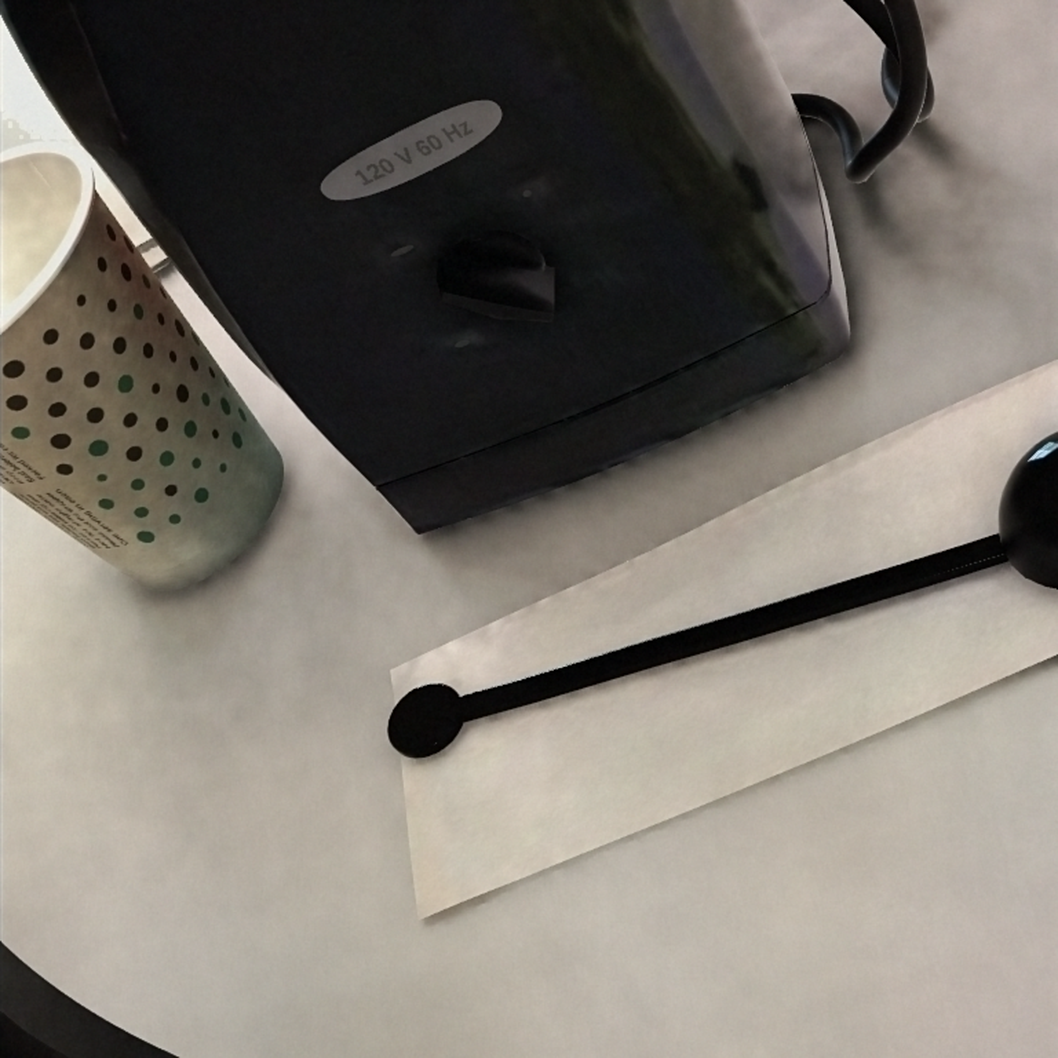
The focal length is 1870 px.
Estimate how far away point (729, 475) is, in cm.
48.3
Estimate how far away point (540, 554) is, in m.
0.50
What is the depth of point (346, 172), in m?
0.42
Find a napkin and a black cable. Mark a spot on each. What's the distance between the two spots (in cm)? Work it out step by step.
Napkin: at (569, 762), depth ≈ 44.7 cm
Black cable: at (905, 51), depth ≈ 44.3 cm
Gap across the image ≈ 18.7 cm
Depth gap = 44.7 - 44.3 = 0.4 cm
Total distance = sqrt(gap across the image^2 + depth gap^2) = sqrt(18.7^2 + 0.4^2) = 18.7 cm
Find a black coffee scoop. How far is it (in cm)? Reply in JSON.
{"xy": [1038, 470], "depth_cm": 40.4}
